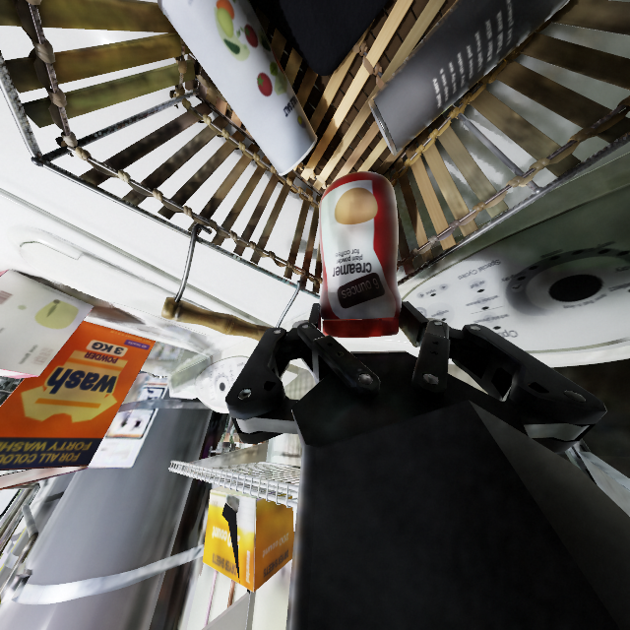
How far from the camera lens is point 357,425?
65 millimetres

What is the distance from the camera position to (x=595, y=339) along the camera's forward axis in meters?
0.178

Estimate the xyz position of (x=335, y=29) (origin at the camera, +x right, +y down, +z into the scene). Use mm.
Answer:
(13, -179, 115)

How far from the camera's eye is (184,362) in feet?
2.147

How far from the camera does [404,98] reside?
4.62 inches

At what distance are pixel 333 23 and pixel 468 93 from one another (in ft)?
0.346

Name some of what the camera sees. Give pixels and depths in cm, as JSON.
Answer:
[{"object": "white cylinder", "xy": [272, 121], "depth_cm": 12.4}, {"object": "dark grey cylinder", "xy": [505, 26], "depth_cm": 9.5}, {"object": "slatted basket", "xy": [27, 69], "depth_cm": 8.3}, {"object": "red-lidded container", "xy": [364, 234], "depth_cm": 13.3}]

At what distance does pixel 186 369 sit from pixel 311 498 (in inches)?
32.68

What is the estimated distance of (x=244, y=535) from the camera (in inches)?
14.19

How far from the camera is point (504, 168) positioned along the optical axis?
0.185 metres

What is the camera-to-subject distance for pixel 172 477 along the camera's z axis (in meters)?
0.798

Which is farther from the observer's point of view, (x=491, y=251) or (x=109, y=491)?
(x=109, y=491)

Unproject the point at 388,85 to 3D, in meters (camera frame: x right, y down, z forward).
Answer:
(0.048, -0.151, 0.120)

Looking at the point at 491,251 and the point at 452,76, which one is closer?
the point at 452,76

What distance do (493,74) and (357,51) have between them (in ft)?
0.308

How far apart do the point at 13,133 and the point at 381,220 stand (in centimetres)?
33.9

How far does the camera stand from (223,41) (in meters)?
0.098

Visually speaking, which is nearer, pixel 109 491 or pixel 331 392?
pixel 331 392
